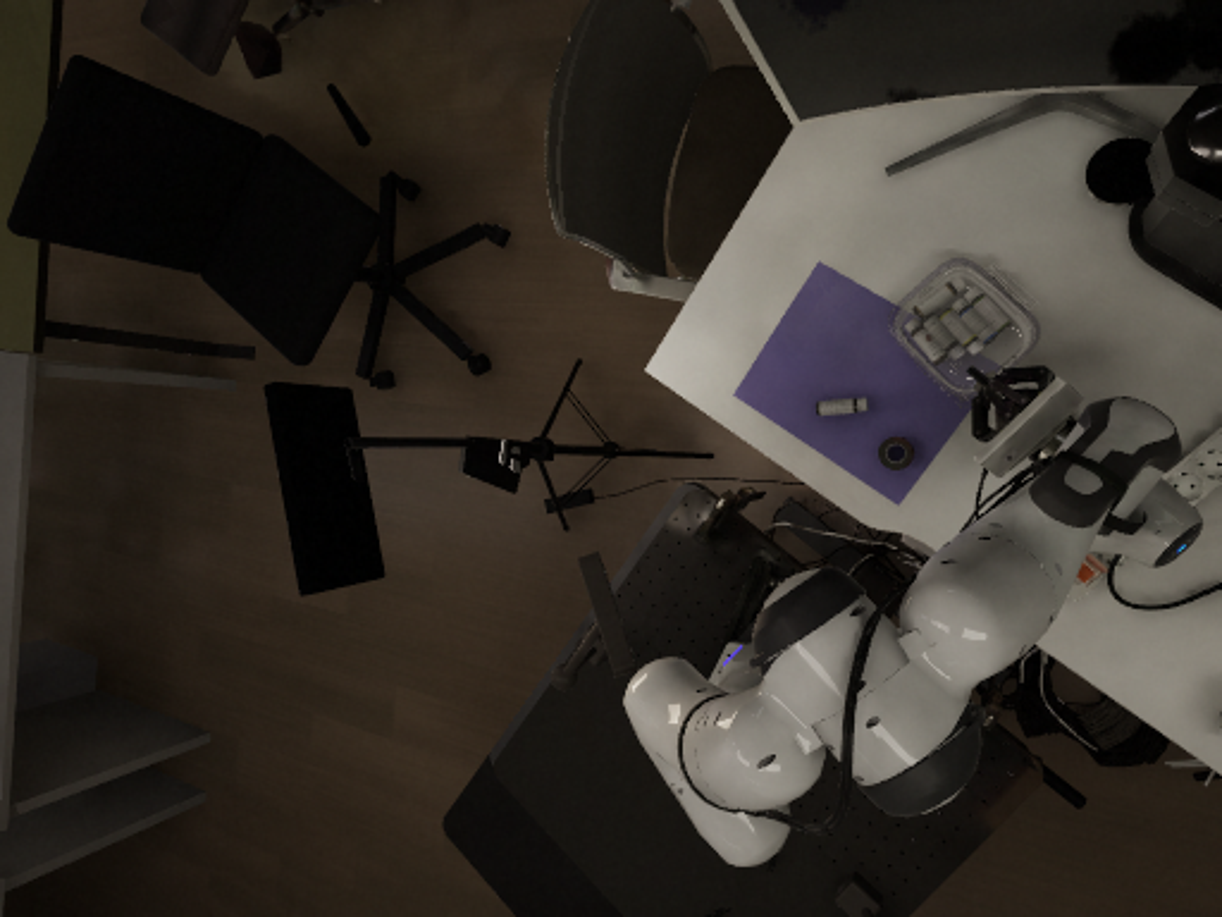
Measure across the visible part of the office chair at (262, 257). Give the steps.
Actual span ≈ 45.7 cm
Edges: (241, 315), (301, 153)
Span in pixels = √((301 − 241)² + (315 − 153)²) = 173 px
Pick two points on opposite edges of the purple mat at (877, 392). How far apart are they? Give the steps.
Actual span ≈ 32.5 cm
Edges: (776, 324), (947, 439)
Span in pixels = √((947 − 776)² + (439 − 324)²) = 206 px
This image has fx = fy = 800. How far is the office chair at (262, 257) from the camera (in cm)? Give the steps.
Distance from the camera = focal length × actual span ÷ span in pixels = 800 × 45.7 ÷ 173 = 211.3 cm
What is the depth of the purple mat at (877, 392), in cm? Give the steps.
Distance from the camera = focal length × actual span ÷ span in pixels = 800 × 32.5 ÷ 206 = 126.2 cm
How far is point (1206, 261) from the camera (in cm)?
102.8
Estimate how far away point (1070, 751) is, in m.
1.82
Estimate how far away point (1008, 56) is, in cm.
99.1
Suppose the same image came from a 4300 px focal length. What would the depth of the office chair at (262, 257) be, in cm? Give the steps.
Distance from the camera = focal length × actual span ÷ span in pixels = 4300 × 45.7 ÷ 173 = 1135.9 cm
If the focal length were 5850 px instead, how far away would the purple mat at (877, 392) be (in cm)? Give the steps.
Distance from the camera = focal length × actual span ÷ span in pixels = 5850 × 32.5 ÷ 206 = 922.9 cm
